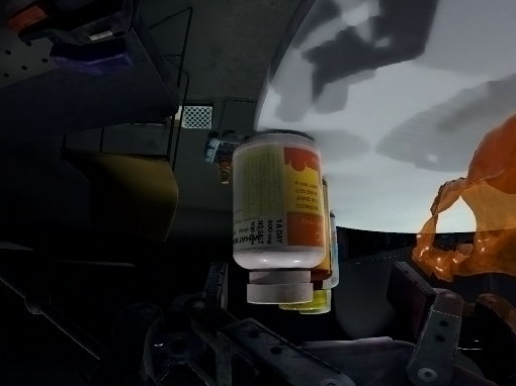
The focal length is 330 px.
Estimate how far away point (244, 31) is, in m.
1.366
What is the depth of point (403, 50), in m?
0.103
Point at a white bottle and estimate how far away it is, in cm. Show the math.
Location: (281, 168)
Edge pixels: (279, 133), (279, 271)
Span in the image = 271 - 133 = 138 px
True span ≈ 7.7 cm
Depth = focal length * true span / span in the image = 330 * 7.7 / 138 = 18.4 cm
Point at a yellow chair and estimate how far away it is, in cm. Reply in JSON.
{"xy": [117, 181], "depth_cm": 138.5}
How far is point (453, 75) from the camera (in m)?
0.113
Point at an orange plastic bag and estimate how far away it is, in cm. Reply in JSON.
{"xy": [510, 231], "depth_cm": 22.3}
